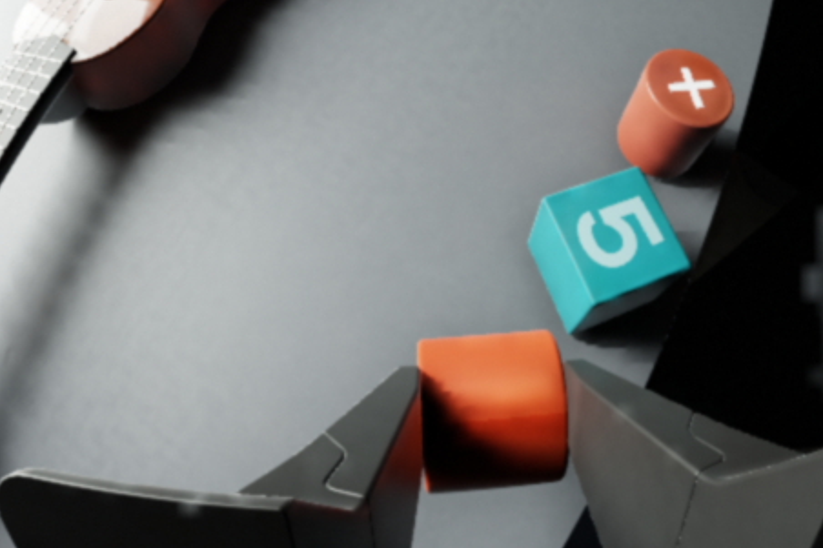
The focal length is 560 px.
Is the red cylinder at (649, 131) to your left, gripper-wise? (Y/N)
N.
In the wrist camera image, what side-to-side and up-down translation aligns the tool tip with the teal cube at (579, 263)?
2.5 cm right, 1.9 cm up.
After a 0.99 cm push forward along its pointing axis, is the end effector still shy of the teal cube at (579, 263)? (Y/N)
Y.
